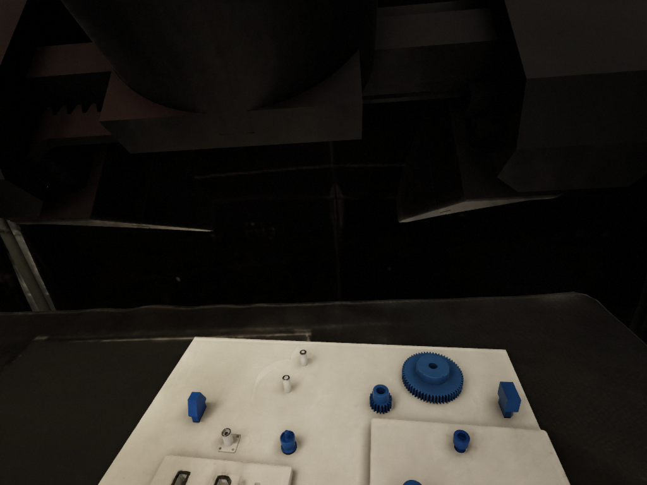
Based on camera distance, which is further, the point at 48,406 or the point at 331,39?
the point at 48,406

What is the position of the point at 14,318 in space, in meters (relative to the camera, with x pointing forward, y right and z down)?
(0.546, -0.467, 0.115)

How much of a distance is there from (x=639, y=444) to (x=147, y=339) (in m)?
0.543

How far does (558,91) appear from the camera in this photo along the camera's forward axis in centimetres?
6.7

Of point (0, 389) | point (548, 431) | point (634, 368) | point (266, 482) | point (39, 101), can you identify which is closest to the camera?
point (39, 101)

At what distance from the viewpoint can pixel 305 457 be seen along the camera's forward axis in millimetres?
319

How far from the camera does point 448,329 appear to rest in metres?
0.462

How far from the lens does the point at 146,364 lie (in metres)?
0.443

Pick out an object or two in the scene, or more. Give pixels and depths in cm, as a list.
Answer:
- large blue gear (447, 379): 36.9 cm
- small blue block (198, 398): 35.3 cm
- small blue gear (381, 401): 34.9 cm
- short blue cylinder (287, 444): 31.6 cm

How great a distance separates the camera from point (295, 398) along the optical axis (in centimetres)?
37.6

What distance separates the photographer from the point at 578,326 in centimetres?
45.1

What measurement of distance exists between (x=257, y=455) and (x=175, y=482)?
0.224 ft

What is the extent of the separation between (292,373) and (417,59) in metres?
0.380

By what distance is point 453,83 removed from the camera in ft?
0.294

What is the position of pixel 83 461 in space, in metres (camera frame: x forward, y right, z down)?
(0.336, -0.224, 0.205)

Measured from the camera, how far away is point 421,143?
127 mm

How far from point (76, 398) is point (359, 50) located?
48.8cm

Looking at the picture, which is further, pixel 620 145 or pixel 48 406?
pixel 48 406
